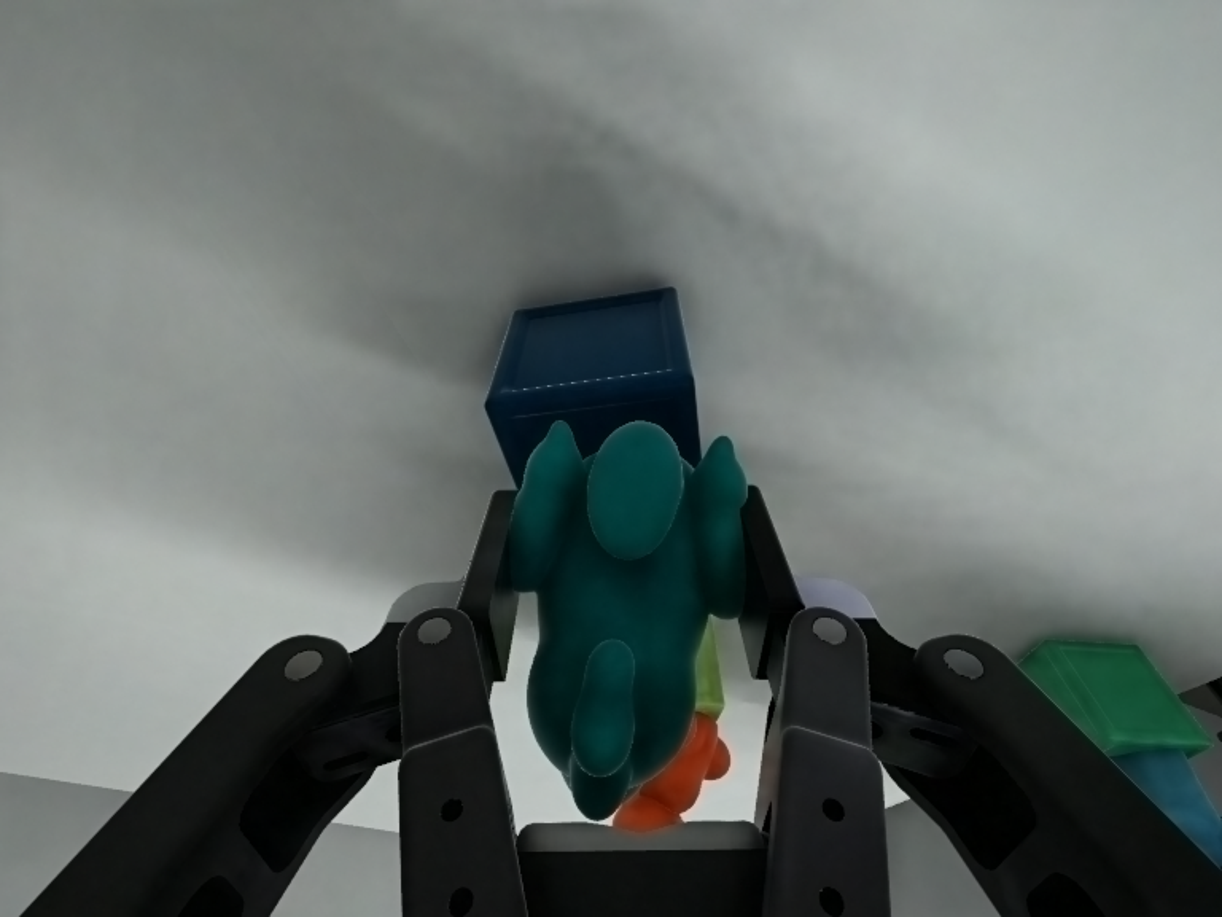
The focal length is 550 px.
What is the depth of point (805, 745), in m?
0.07
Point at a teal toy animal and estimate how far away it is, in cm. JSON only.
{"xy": [616, 645], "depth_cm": 9.4}
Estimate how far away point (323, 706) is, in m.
0.08
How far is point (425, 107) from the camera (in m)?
0.14
